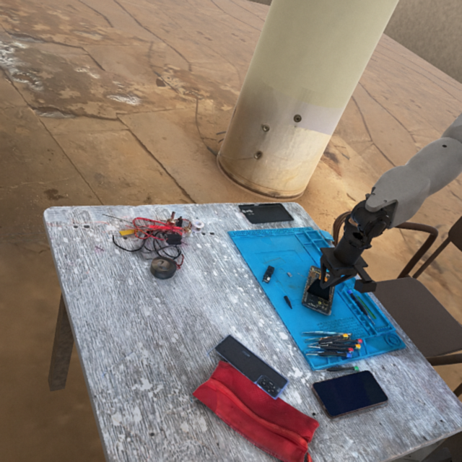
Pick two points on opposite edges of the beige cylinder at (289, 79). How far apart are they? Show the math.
Physical size ~ 57.8 cm
Edge pixels: (251, 60), (345, 107)
Apparent size = sqrt((345 - 251)**2 + (107 - 60)**2) = 105 px
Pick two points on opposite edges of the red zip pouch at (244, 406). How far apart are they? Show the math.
Physical size ~ 22.0 cm
Edge pixels: (206, 381), (307, 447)
Apparent size = sqrt((307 - 206)**2 + (447 - 381)**2) = 121 px
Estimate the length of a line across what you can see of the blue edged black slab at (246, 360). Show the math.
Physical size ~ 16.1 cm
Edge pixels: (222, 340), (283, 390)
Apparent size = sqrt((283 - 222)**2 + (390 - 340)**2) = 79 px
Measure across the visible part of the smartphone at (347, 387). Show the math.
Physical size ~ 8.7 cm
Edge pixels: (344, 375), (355, 412)
Apparent size = sqrt((355 - 344)**2 + (412 - 375)**2) = 39 px
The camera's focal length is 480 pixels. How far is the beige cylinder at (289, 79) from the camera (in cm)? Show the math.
Depth = focal length * physical size / apparent size = 480 * 57.8 / 105 = 264.2 cm
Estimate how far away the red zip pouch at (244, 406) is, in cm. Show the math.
Depth = focal length * physical size / apparent size = 480 * 22.0 / 121 = 87.3 cm
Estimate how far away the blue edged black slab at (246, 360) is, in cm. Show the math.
Depth = focal length * physical size / apparent size = 480 * 16.1 / 79 = 97.8 cm
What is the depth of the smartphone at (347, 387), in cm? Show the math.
Depth = focal length * physical size / apparent size = 480 * 8.7 / 39 = 107.1 cm
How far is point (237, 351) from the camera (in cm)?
102.3
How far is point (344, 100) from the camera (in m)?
2.62
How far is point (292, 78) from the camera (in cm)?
246.4
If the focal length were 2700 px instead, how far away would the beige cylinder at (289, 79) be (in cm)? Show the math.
Depth = focal length * physical size / apparent size = 2700 * 57.8 / 105 = 1486.3 cm
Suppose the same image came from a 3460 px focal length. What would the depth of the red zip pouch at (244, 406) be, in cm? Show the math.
Depth = focal length * physical size / apparent size = 3460 * 22.0 / 121 = 629.1 cm
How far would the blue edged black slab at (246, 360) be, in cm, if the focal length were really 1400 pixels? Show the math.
Depth = focal length * physical size / apparent size = 1400 * 16.1 / 79 = 285.3 cm
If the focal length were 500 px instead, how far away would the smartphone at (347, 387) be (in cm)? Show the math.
Depth = focal length * physical size / apparent size = 500 * 8.7 / 39 = 111.5 cm
